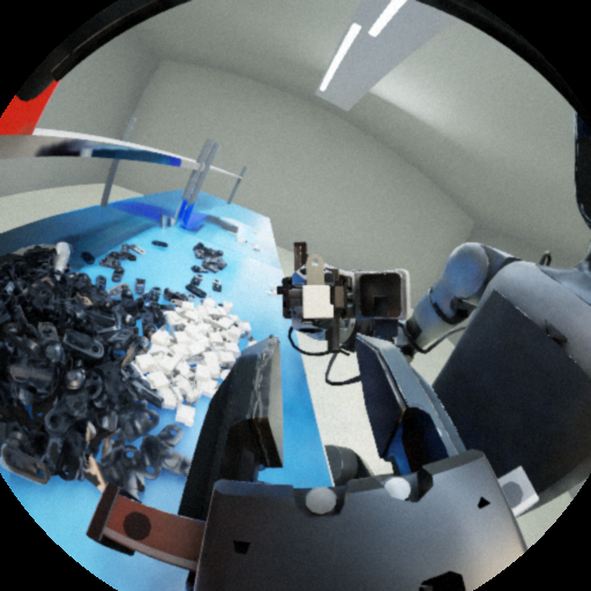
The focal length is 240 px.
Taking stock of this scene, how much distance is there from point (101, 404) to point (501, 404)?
304 millimetres

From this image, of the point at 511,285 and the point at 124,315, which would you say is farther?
the point at 124,315

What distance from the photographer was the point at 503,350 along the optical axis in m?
0.130

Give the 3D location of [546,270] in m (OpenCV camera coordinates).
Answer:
(0.223, -0.022, 0.125)

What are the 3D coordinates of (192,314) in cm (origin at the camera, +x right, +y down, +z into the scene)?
(-14.9, 2.8, 32.1)

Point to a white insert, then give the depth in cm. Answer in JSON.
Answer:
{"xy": [318, 305], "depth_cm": 12.3}

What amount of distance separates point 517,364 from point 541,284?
2.82 inches

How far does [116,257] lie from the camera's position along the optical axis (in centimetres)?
35.5

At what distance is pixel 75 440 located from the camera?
10.1 centimetres

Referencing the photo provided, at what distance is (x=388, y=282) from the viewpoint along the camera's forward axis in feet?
0.648

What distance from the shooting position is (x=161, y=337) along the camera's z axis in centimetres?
25.1

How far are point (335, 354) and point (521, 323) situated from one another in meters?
0.244

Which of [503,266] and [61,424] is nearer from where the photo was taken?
[61,424]

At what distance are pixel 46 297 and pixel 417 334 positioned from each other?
18.01 inches

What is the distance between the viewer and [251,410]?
0.167 feet

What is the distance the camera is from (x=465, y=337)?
0.601 ft

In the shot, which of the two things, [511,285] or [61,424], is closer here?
[61,424]

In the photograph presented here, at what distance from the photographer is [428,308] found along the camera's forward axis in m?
0.287
